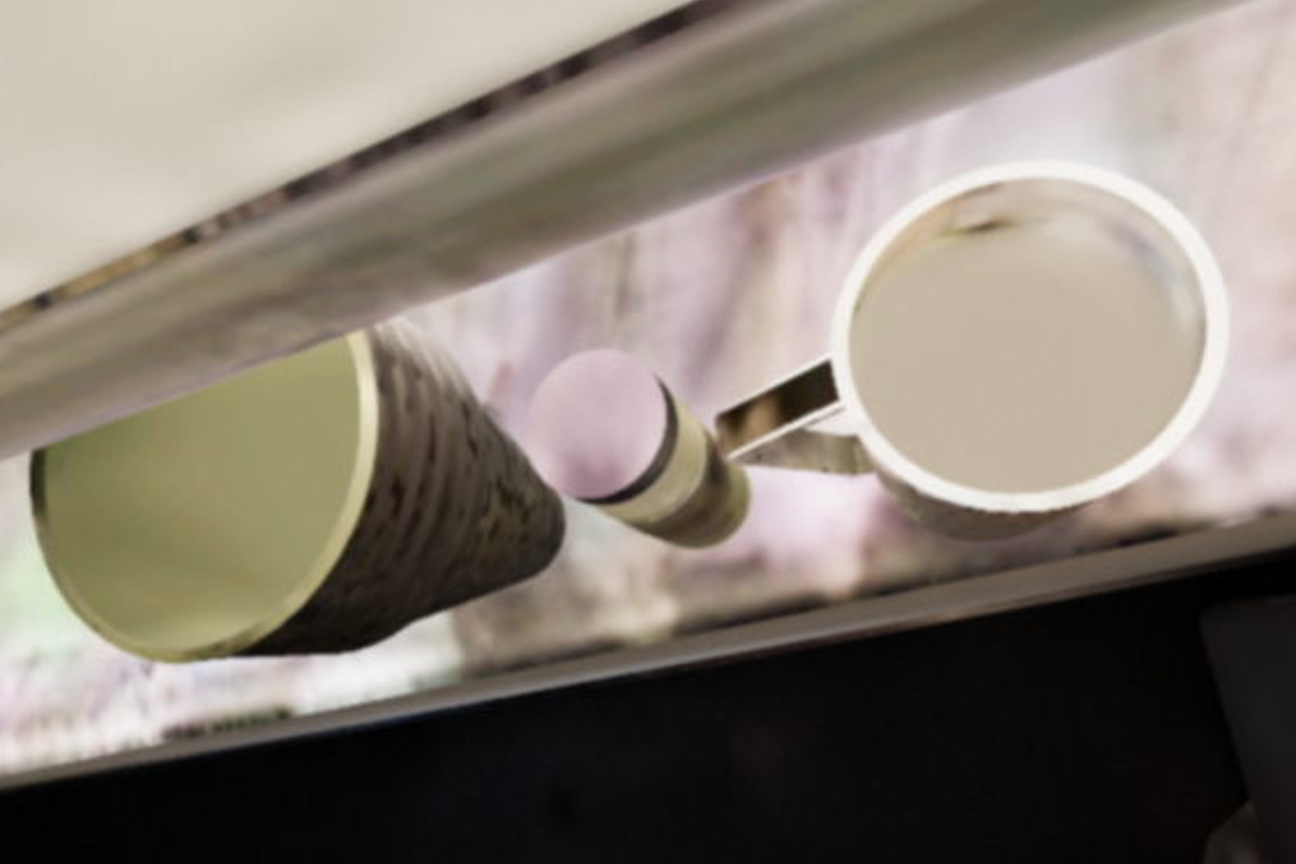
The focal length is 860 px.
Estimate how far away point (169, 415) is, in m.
0.220
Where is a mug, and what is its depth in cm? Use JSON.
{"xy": [972, 427], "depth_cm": 26.9}
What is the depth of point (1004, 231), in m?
0.205
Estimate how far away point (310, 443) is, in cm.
25.5
